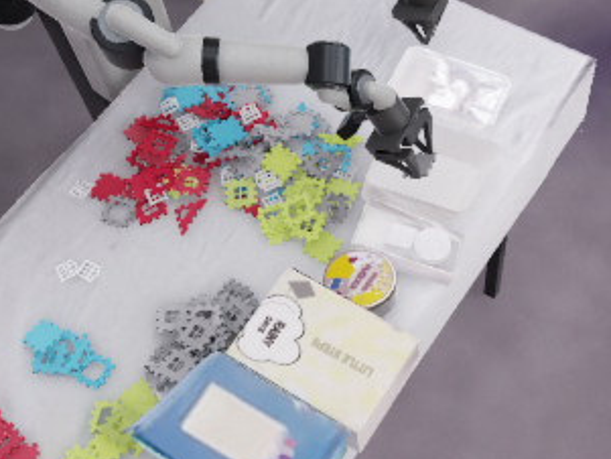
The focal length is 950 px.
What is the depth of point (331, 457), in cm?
127.2
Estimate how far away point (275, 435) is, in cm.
129.3
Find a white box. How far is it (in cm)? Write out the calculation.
Pixel: (370, 220)
Endpoints: (359, 223), (458, 263)
Size in the image = √((458 − 359)² + (263 − 223)²) = 107 px
Physical size ≈ 17.4 cm
Distance = focal length × physical size / size in the image = 950 × 17.4 / 107 = 154.5 cm
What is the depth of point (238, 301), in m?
1.457
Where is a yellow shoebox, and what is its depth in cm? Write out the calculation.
Pixel: (335, 350)
Endpoints: (260, 304), (393, 399)
Size in the image = √((393 − 260)² + (399 − 304)²) = 163 px
Physical size ≈ 23.7 cm
Distance = focal length × physical size / size in the image = 950 × 23.7 / 163 = 138.1 cm
